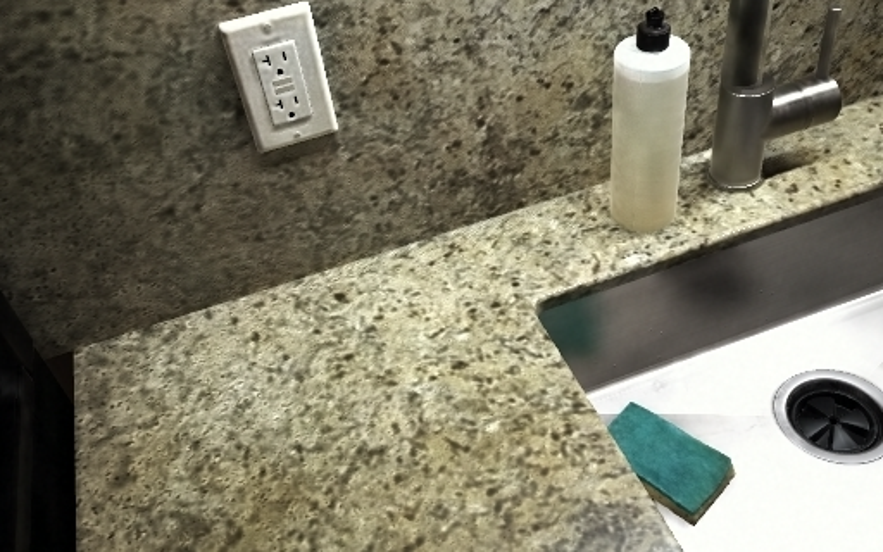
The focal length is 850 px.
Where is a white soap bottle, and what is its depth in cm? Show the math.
Location: (652, 109)
Endpoints: (612, 131), (682, 135)
Apparent size = sqrt((682 - 612)^2 + (135 - 131)^2) = 70 px
Real size: about 6.0 cm
Depth = focal length * real size / apparent size = 850 * 6.0 / 70 = 72.9 cm
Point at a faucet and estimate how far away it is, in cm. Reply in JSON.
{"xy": [749, 18], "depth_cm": 52.6}
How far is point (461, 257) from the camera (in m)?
0.80
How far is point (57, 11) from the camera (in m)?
0.59
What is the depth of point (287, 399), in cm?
69.8
